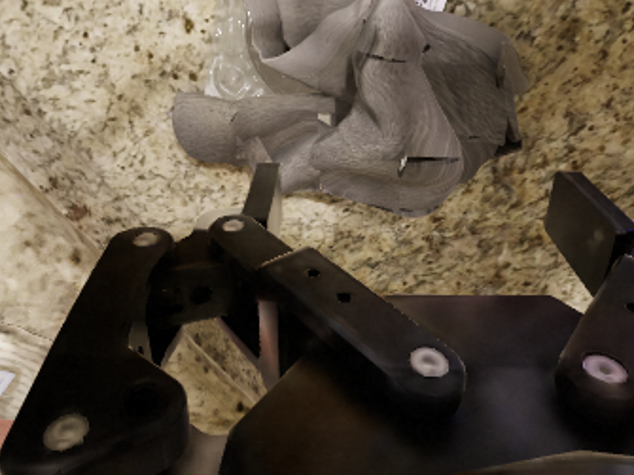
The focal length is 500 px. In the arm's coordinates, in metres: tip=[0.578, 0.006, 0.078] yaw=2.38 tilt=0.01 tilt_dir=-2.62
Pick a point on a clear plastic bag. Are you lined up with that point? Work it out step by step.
Clear plastic bag: at (245, 70)
Going straight down, the gripper lands at: (374, 74)
Gap right in the picture ≈ -0.095 m
Gap up in the picture ≈ -0.023 m
Picture right, in the arm's axes = (cos(yaw), sin(yaw)) = (cos(2.38), sin(2.38)) = (-0.724, 0.690)
Picture up, in the arm's axes = (-sin(yaw), cos(yaw)) = (-0.690, -0.724)
Move = gap right · picture right + gap up · picture up = -0.095 · (-0.724, 0.690) + (-0.023) · (-0.690, -0.724) = (0.085, -0.049) m
Goal = tip + move = (0.578, 0.006) + (0.085, -0.049) = (0.663, -0.043) m
Distance to move = √(0.085² + (-0.049)²) = 0.098 m
Lined up (within 0.02 m)? 0.098 ≥ 0.02, so no
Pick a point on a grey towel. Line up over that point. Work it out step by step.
Grey towel: at (381, 110)
Going straight down, the gripper lands at: (374, 74)
Gap right in the picture ≈ 0.006 m
Gap up in the picture ≈ -0.023 m
Picture right, in the arm's axes = (cos(yaw), sin(yaw)) = (cos(2.38), sin(2.38)) = (-0.724, 0.690)
Picture up, in the arm's axes = (-sin(yaw), cos(yaw)) = (-0.690, -0.724)
Move = gap right · picture right + gap up · picture up = 0.006 · (-0.724, 0.690) + (-0.023) · (-0.690, -0.724) = (0.012, 0.021) m
Goal = tip + move = (0.578, 0.006) + (0.012, 0.021) = (0.590, 0.027) m
Distance to move = √(0.012² + 0.021²) = 0.024 m
Lined up to begin with (within 0.02 m)? 0.024 ≥ 0.02, so no
